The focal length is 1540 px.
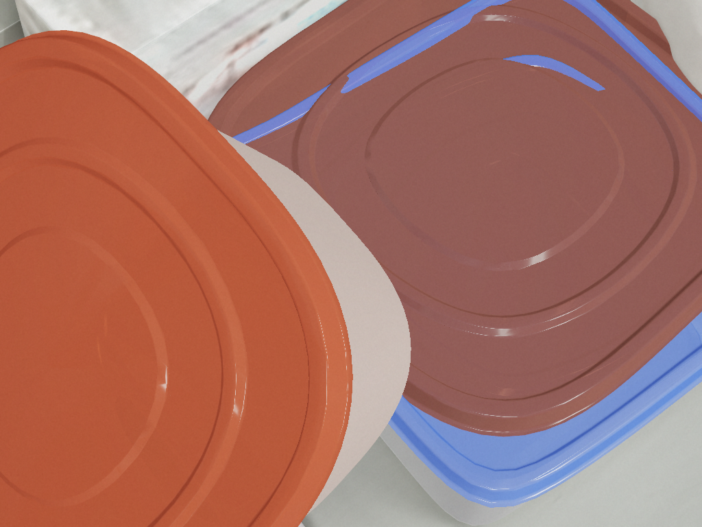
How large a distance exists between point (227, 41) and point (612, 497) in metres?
0.212

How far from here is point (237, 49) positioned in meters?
0.537

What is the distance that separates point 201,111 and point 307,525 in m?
0.152

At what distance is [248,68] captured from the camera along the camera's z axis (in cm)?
55.1

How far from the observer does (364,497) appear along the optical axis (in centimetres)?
55.0

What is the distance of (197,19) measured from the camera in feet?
1.666

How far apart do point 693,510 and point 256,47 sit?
0.227 metres

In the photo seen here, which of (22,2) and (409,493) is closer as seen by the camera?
(22,2)

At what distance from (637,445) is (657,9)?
0.517 feet

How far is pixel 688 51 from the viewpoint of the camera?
530 mm

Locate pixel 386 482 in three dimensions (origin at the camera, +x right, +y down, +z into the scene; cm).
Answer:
(1.3, 7.9, 55.3)

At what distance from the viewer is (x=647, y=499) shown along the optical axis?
551 millimetres

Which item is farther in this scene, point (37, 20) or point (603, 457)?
point (603, 457)

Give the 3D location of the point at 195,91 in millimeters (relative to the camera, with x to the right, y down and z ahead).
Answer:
(-55, -60, 537)

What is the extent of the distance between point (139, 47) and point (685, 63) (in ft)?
0.620

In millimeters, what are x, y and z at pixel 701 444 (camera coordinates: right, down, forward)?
(128, 66, 562)

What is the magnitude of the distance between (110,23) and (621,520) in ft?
0.813

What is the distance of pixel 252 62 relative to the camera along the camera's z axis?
1.803 feet

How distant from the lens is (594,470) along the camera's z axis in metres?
0.556

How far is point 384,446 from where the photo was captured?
1.837 feet

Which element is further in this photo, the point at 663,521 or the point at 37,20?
the point at 663,521
